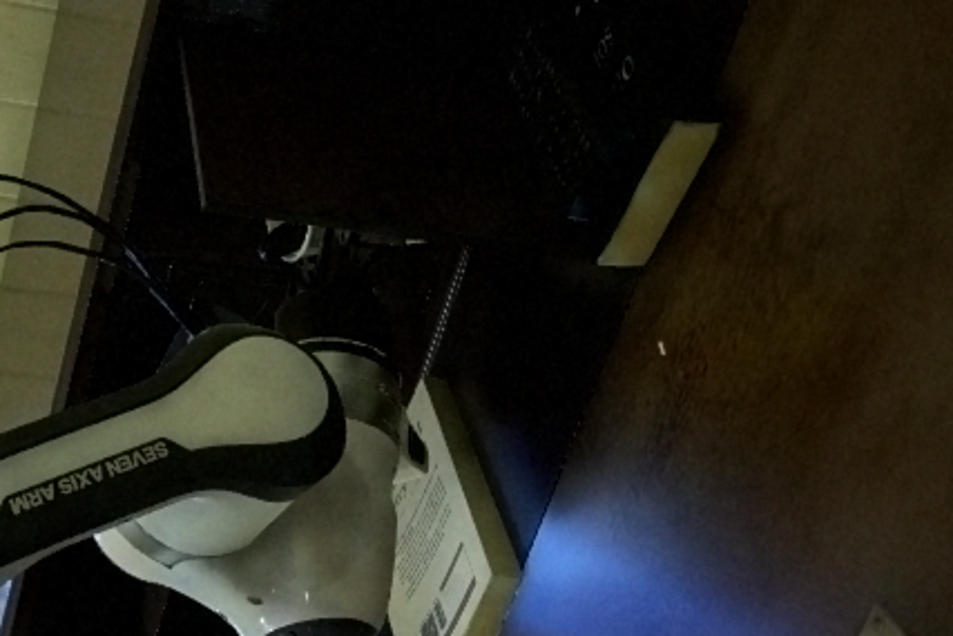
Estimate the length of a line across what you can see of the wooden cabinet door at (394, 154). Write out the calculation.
Real size ≈ 22.4 cm
Endpoints: (189, 117), (533, 179)
Size in pixels = sqrt((533 - 189)^2 + (179 - 117)^2) = 350 px
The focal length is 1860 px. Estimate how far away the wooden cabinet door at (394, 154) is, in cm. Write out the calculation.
Depth = focal length * real size / size in pixels = 1860 * 22.4 / 350 = 119.0 cm
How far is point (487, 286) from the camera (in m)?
1.27
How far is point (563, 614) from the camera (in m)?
1.14
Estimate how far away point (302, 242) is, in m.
1.22
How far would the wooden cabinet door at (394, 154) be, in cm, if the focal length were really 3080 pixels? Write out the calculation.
Depth = focal length * real size / size in pixels = 3080 * 22.4 / 350 = 197.1 cm
